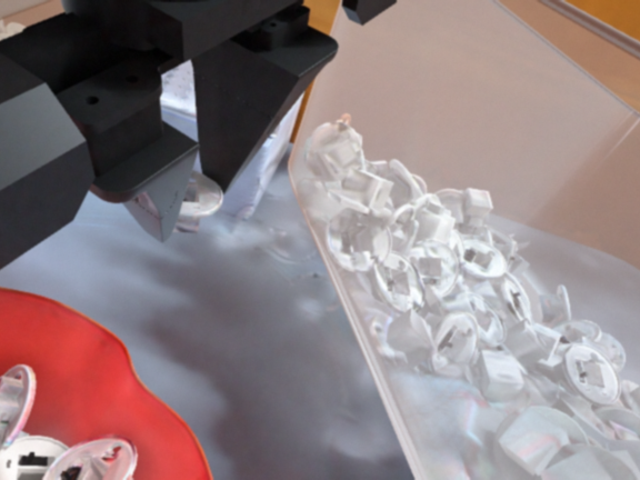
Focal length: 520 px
Query: Which one is more in the foreground, the point at (192,48) or the point at (165,187)? Answer in a sentence.
Result: The closer one is the point at (192,48).
Query: Please give distance of the point at (142,73) from the point at (152,120). Tell me briefly.
Result: 0.012m or so.
Query: Which has the lower depth value, the point at (152,120) or the point at (280,140)? Answer in a sentence.
Result: The closer one is the point at (152,120).
Query: need distance the point at (165,187) to the point at (192,48)
Tell me briefly.
Result: About 0.041m, straight-line.
Query: Is the distance from the camera to the point at (57,395) greater than the distance to the point at (142,73)? Write 1 for yes and 0 for no.
Result: 1
